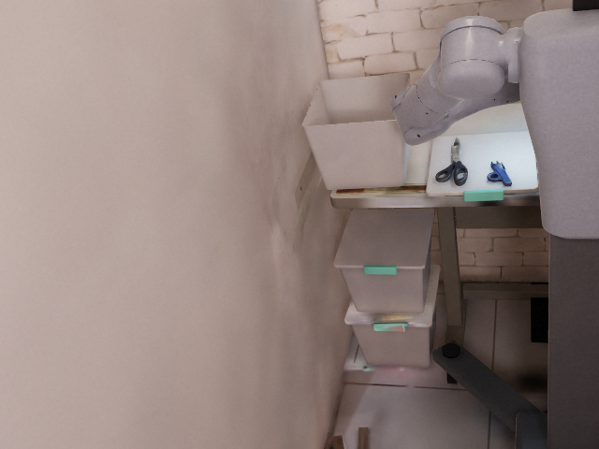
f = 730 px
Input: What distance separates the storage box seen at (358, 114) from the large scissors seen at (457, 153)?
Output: 0.31 m
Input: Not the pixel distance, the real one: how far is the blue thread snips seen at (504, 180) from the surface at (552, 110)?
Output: 0.58 m
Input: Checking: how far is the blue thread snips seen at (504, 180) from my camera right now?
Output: 1.83 m
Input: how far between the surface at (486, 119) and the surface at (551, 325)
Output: 0.78 m
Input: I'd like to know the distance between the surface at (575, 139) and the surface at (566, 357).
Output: 0.56 m
